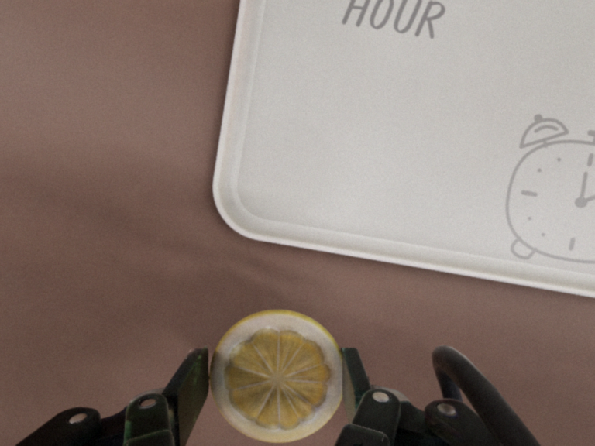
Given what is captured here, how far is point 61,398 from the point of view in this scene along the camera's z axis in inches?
9.35

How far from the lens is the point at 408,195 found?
217 millimetres

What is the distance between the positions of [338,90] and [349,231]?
9.2 cm

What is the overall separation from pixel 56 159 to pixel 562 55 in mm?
338

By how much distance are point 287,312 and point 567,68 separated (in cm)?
23.2

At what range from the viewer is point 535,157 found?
214mm

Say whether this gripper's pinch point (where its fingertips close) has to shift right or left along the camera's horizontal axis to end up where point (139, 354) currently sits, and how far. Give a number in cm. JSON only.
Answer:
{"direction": "left", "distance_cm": 10.3}

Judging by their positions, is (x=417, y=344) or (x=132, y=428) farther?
(x=417, y=344)

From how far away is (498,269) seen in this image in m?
0.22

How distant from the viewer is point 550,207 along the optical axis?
21.5 centimetres

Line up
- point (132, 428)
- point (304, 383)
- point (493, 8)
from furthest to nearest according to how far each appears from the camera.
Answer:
1. point (493, 8)
2. point (304, 383)
3. point (132, 428)

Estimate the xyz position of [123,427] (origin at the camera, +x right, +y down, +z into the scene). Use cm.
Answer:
(-5.3, 6.2, 10.1)

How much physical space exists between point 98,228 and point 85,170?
0.133 ft

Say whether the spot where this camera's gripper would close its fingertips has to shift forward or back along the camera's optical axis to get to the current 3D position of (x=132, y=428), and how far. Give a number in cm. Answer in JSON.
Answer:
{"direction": "back", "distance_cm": 6.2}

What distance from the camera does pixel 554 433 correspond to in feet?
0.75

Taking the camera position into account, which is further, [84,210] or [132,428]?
[84,210]

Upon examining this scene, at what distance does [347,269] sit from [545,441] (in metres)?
0.18

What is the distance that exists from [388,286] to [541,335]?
0.357ft

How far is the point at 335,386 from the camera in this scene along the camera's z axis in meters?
0.15

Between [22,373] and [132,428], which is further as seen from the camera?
[22,373]

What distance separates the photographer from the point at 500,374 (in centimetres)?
22.7

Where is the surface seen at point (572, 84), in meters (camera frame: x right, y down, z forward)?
(0.175, -0.088, 0.210)

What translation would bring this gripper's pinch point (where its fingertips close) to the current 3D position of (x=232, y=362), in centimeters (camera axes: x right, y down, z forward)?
(-2.0, -0.5, -0.8)

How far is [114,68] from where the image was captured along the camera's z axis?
0.22 metres

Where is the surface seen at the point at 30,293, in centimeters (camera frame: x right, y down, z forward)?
(-18.8, 5.0, 23.4)

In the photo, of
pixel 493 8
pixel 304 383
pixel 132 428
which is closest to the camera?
pixel 132 428

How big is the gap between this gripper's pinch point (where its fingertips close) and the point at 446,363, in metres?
0.09
